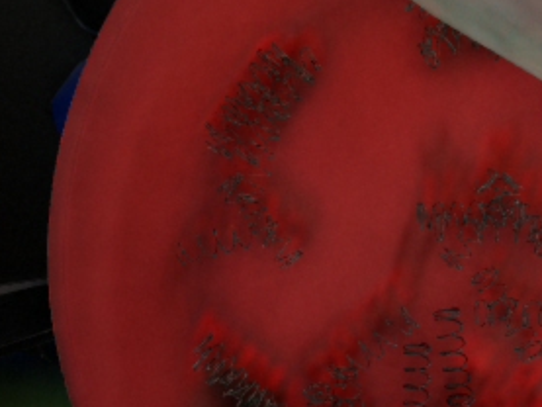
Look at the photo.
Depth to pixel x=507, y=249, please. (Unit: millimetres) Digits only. 135
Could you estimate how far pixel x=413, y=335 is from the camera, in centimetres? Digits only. 14.0
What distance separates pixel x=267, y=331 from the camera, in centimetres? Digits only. 14.8
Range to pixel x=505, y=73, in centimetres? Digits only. 13.6
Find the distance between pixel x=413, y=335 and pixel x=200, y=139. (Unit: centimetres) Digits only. 8.7
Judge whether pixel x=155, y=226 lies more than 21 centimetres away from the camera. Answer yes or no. no
